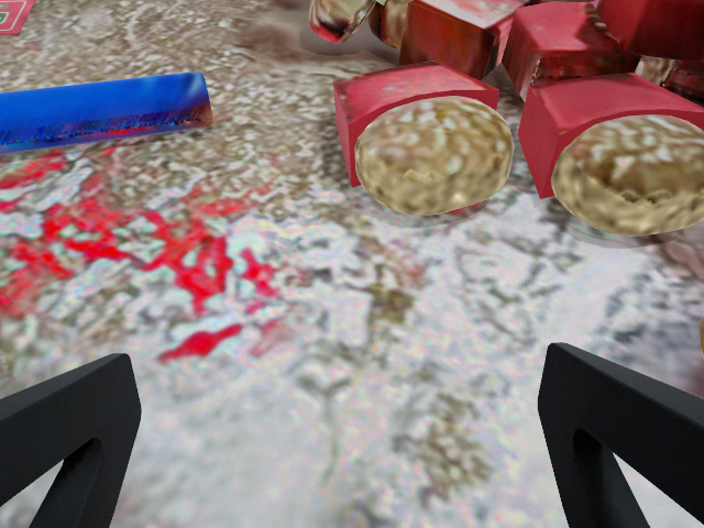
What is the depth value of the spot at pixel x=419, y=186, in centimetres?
It's about 21.7 centimetres away.
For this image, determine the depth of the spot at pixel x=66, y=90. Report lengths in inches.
Looks like 9.8 inches.
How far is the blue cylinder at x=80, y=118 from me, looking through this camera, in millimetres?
Maybe 248 millimetres.
